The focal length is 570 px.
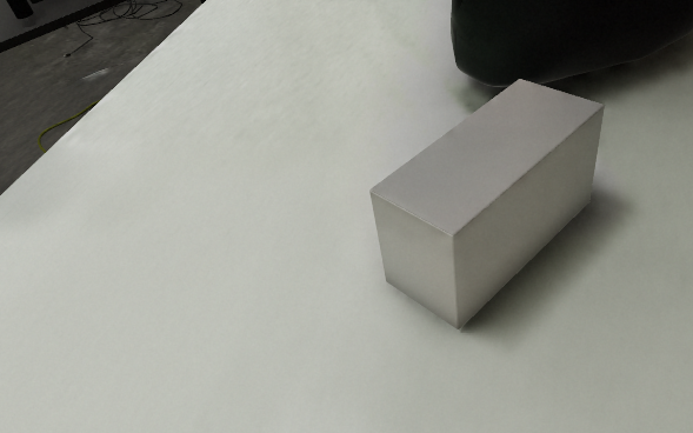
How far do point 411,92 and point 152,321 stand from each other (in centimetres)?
20.5

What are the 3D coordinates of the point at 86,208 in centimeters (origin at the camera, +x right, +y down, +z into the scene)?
(-14.6, -0.4, 32.3)

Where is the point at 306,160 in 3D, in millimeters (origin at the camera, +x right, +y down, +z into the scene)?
(-22, -31, 322)

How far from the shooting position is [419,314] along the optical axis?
9.08 inches

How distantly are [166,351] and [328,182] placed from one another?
0.388 feet

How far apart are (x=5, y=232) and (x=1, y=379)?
10.7 cm

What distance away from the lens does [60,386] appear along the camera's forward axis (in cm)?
23.4

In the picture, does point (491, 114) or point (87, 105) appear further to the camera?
point (87, 105)

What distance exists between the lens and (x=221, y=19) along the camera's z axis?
49.5 cm

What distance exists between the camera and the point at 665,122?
294mm

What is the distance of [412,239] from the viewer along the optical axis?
208 mm

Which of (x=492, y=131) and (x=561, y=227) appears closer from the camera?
(x=492, y=131)

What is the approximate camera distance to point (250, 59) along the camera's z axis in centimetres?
42.9

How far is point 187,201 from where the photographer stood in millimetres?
312

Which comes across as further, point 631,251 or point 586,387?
point 631,251

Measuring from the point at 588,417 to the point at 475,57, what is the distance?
200 mm

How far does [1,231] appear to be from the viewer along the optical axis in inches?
12.61
